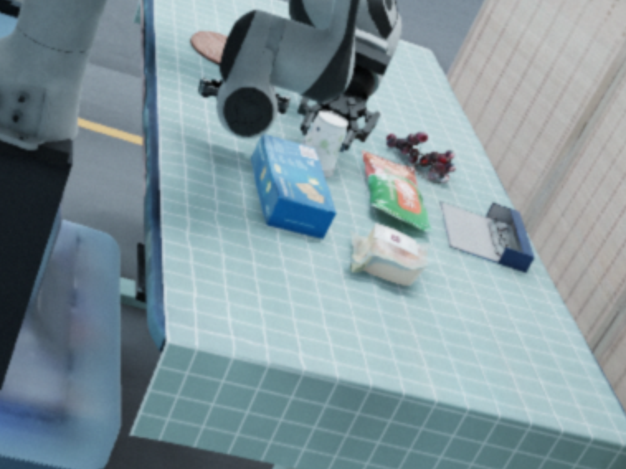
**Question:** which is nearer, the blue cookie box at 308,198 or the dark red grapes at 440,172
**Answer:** the blue cookie box

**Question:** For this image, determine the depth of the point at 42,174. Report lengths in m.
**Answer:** 1.70 meters

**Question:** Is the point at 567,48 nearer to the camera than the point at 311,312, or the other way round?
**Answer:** the point at 311,312

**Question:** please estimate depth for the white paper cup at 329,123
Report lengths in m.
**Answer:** 1.93 meters

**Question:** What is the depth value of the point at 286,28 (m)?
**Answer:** 1.66 meters

